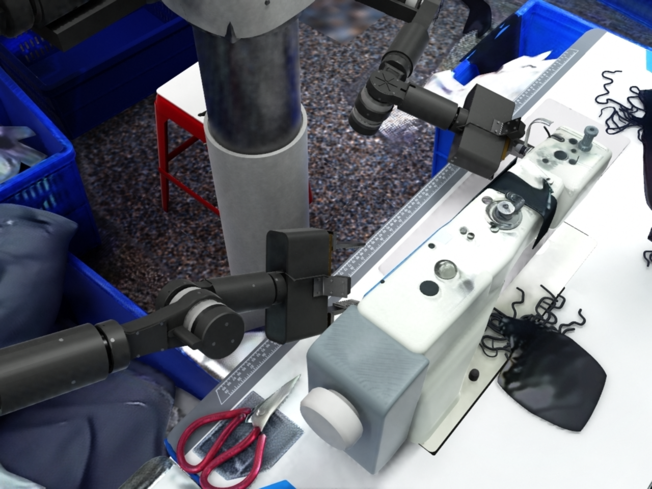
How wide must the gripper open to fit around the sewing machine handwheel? about 7.3 centimetres
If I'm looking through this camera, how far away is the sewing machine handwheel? about 74.6 centimetres
